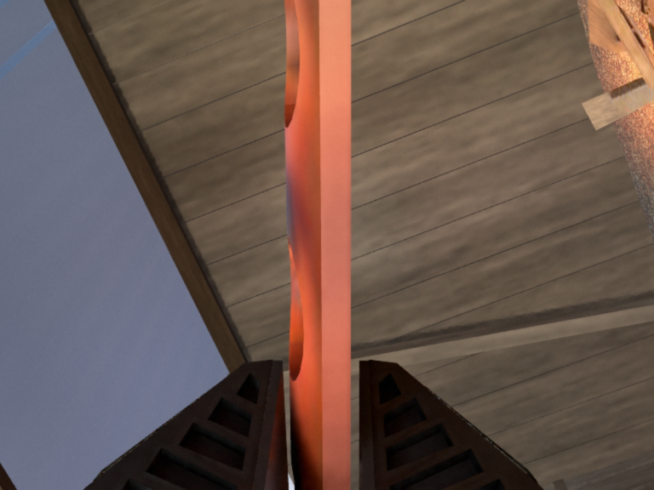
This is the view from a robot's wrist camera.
- spatial distance the point at (x=514, y=489) to the copper-red metal plate at (x=323, y=106): 4.0 cm
- the copper-red metal plate at (x=323, y=106) observed depth: 7.9 cm
- the point at (x=329, y=290) range from camera: 8.4 cm
- Euclidean the point at (x=329, y=290)–the point at (x=288, y=125): 1.9 cm
- distance the point at (x=421, y=387) to the point at (x=306, y=428): 1.4 cm
